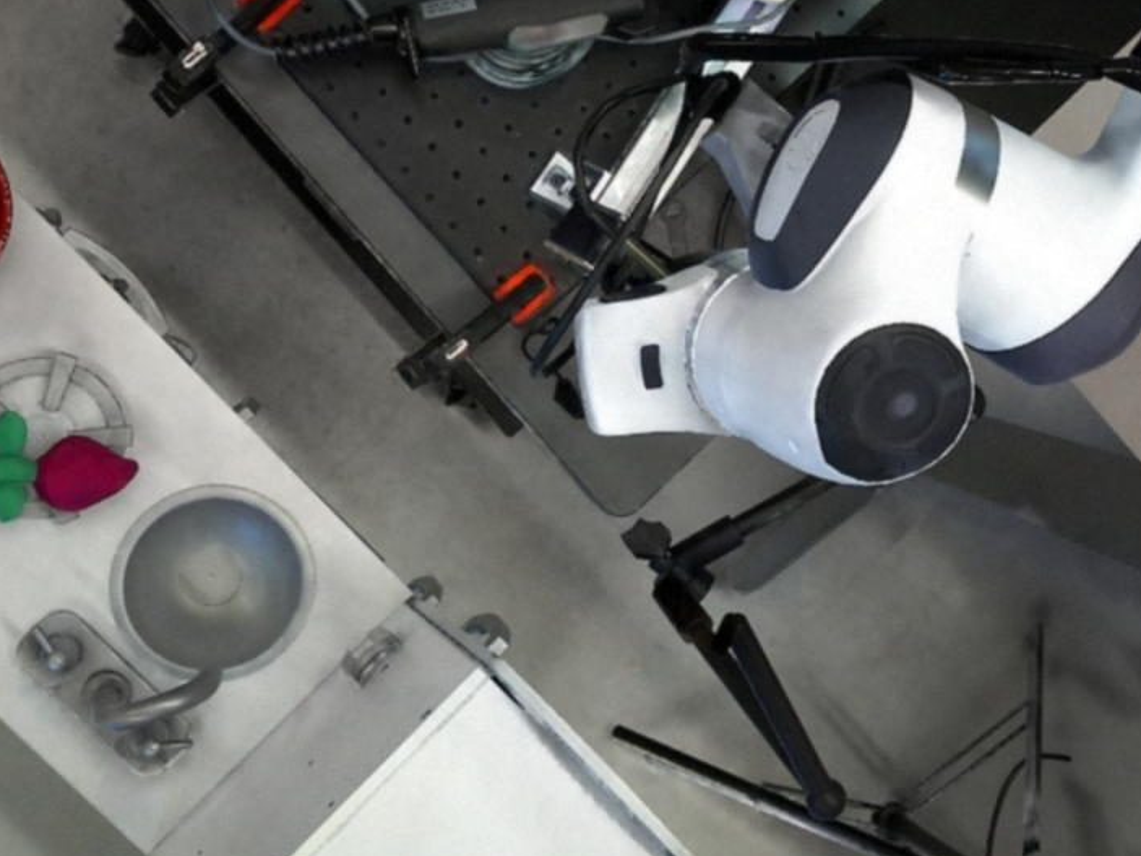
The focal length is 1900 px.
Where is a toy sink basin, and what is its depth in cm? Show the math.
Location: (226, 543)
Endpoints: (109, 583), (316, 583)
Size in the image = 316 − 109 = 207 px
Real size ≈ 16.6 cm
Distance from the camera = focal length × real size ÷ size in the image = 1900 × 16.6 ÷ 207 = 152.4 cm
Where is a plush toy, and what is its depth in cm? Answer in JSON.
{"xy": [88, 470], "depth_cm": 150.0}
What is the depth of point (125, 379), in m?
1.571
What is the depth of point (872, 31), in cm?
144.8
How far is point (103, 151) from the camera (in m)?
1.981
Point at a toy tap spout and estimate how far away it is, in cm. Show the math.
Location: (103, 705)
Endpoints: (91, 712), (220, 685)
Size in the image = √((220 − 91)² + (712 − 685)²) = 132 px
Real size ≈ 9.6 cm
Distance from the camera = focal length × real size ÷ size in the image = 1900 × 9.6 ÷ 132 = 138.2 cm
